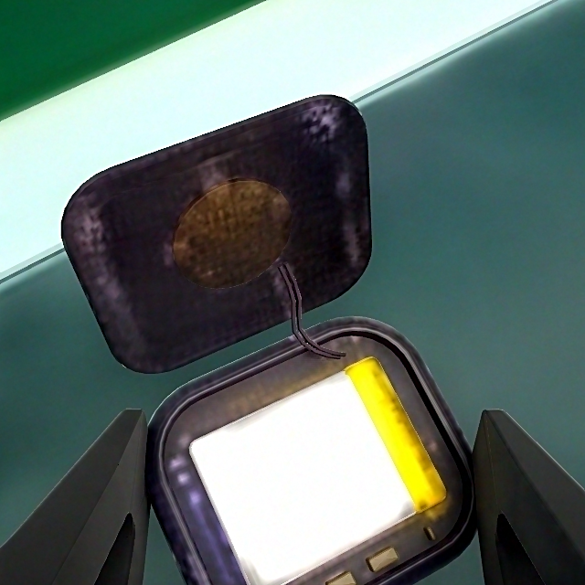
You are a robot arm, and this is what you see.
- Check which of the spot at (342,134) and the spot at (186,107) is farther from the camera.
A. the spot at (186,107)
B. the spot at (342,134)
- A. the spot at (186,107)
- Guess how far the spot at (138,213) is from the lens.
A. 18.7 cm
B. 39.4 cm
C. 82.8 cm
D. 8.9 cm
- D. 8.9 cm
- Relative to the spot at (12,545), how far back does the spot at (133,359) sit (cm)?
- 2.9 cm.
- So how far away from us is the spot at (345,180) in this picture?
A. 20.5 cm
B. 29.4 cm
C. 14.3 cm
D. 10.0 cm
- D. 10.0 cm
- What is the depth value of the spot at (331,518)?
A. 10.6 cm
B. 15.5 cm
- A. 10.6 cm
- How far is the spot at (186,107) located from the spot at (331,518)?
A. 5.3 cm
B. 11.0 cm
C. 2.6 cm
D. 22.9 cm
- B. 11.0 cm
